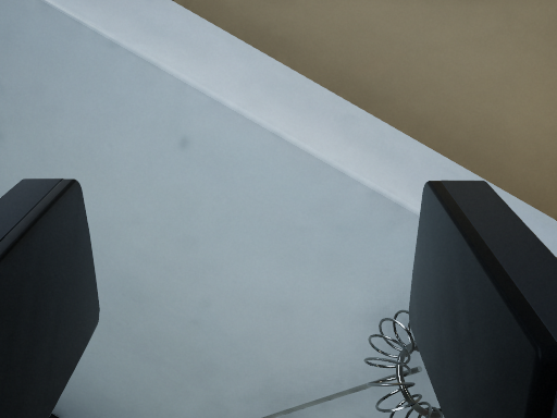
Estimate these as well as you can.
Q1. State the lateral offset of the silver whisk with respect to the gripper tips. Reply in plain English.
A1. To line the gripper up with the silver whisk, it needs to move 1.9 inches right.

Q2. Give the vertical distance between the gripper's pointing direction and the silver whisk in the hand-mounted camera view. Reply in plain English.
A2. Viewed through the wrist-mounted camera, the silver whisk is displaced vertically from the gripper's boresight by 3.4 inches down.

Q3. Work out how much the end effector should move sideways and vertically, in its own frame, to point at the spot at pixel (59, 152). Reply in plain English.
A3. The alignment correction needed for the spot at pixel (59, 152) in the tool frame is 3.2 inches left and 1.3 inches down.

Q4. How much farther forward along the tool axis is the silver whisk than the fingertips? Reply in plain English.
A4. The approach-axis offset between the TCP and the silver whisk is 3.4 inches.

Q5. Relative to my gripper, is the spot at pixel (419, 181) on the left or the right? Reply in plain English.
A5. Compared with the jaws, the spot at pixel (419, 181) is off to the right.

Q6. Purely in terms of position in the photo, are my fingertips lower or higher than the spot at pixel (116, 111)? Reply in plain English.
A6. In the photo, the fingertips appear lower than the spot at pixel (116, 111).

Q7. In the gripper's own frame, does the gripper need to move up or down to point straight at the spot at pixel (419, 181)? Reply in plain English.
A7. To aim directly at the spot at pixel (419, 181), the end effector must shift, in its own frame, down.

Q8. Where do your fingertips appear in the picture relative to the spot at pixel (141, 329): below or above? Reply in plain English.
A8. The fingertips appear above the spot at pixel (141, 329) in the picture.

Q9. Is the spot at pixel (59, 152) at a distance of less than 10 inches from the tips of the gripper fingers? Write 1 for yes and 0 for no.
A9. 1

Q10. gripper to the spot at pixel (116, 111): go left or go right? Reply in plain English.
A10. Relative to my fingers, the spot at pixel (116, 111) is on my left.

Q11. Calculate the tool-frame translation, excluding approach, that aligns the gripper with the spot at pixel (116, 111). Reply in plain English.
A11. To line the gripper up with the spot at pixel (116, 111) in its own frame, it should move 2.0 inches left and 0.5 inches down.

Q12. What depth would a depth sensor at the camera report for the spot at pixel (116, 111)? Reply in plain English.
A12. In this image, the depth of the spot at pixel (116, 111) is roughly 7.8 inches.

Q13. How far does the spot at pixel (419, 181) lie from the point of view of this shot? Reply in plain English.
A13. In this image, the depth of the spot at pixel (419, 181) is roughly 7.5 inches.

